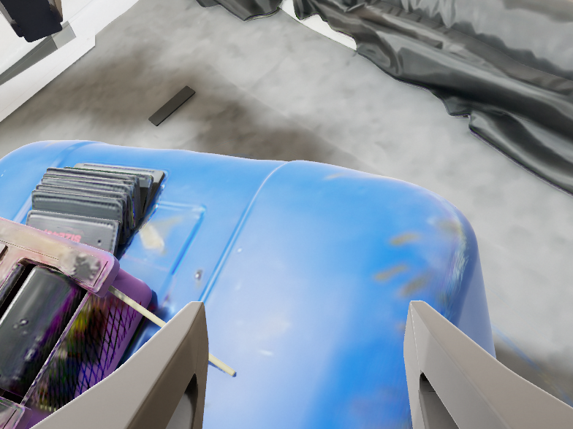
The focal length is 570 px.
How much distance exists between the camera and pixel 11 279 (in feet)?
0.783

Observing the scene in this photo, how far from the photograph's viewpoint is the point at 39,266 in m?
0.238

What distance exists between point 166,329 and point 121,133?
0.686m

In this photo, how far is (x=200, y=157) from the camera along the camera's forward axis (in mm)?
320

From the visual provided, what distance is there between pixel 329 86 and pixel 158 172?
1.269 ft

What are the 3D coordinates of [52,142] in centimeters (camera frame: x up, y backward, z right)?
(4.7, -37.7, -15.4)

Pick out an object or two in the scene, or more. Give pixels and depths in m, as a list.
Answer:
- white paper offcut (6, 104): 0.891 m
- stacked label (85, 201): 0.298 m

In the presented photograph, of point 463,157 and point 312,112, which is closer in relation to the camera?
point 463,157

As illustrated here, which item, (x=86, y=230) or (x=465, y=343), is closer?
(x=465, y=343)

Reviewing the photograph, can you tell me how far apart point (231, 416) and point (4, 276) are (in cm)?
11.3

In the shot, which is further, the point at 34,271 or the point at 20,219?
the point at 20,219

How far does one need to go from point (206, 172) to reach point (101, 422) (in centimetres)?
23.9

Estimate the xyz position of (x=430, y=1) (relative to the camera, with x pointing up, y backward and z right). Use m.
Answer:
(0.221, -0.591, 0.150)

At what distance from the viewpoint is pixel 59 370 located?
0.226 m

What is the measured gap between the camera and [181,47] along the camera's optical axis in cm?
80.8

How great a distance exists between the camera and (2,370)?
216mm

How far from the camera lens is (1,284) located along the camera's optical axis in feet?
0.781

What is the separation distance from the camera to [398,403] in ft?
0.695
